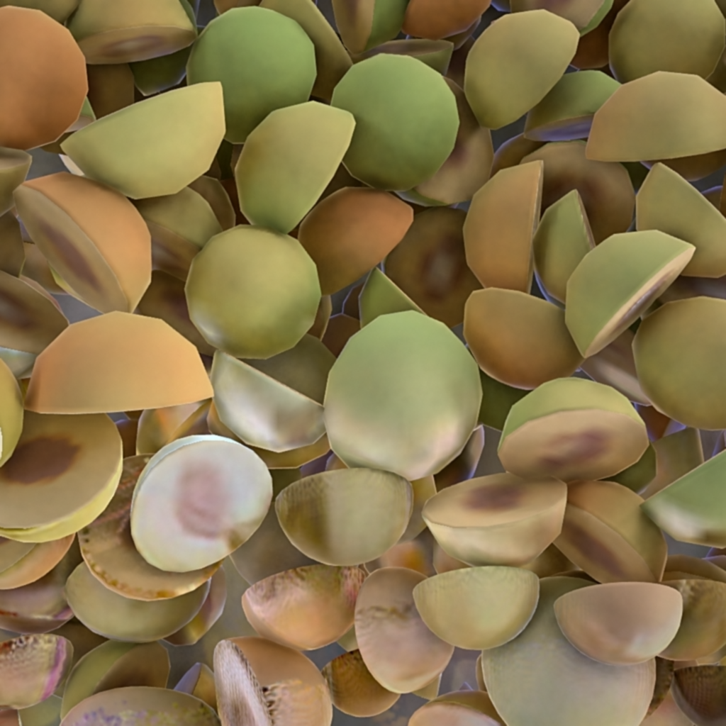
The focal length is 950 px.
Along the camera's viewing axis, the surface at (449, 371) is 34 cm out.
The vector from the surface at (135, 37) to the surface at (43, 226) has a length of 9 cm.
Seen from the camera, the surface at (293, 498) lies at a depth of 34 cm.
